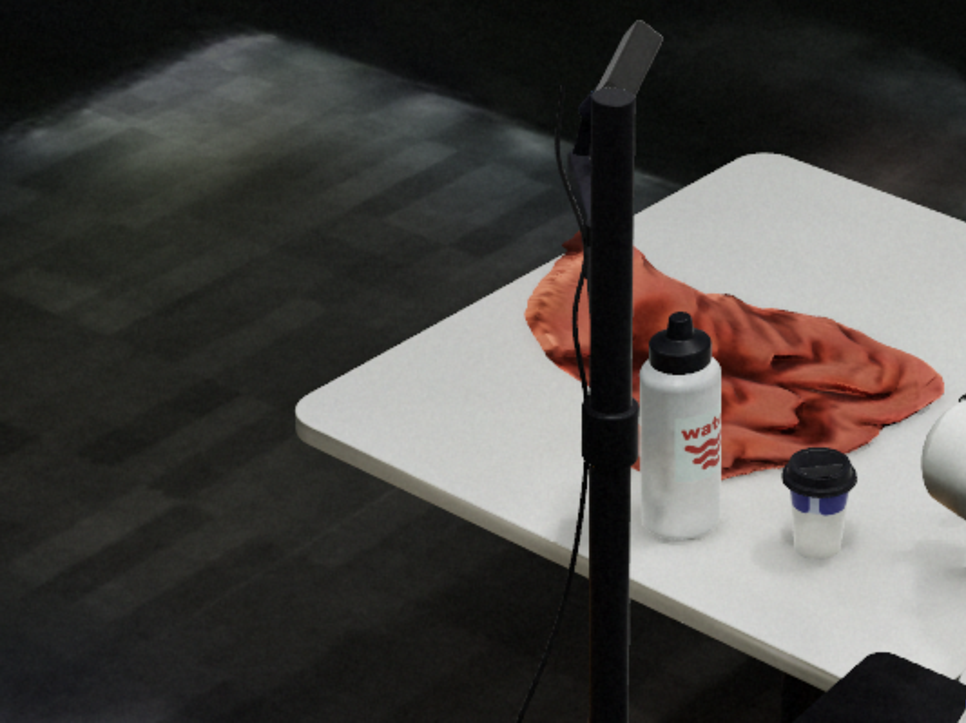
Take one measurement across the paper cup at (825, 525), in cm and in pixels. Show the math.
True size ≈ 5.6 cm
Endpoints: (792, 525), (844, 525)
Size in pixels = 844 - 792 = 52 px
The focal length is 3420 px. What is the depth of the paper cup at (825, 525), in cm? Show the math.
Depth = focal length × true size / size in pixels = 3420 × 5.6 / 52 = 368.3 cm
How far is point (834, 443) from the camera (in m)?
3.91
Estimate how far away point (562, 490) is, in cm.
383.1
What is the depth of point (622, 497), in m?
2.85
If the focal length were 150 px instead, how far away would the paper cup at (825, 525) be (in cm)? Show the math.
Depth = focal length × true size / size in pixels = 150 × 5.6 / 52 = 16.2 cm
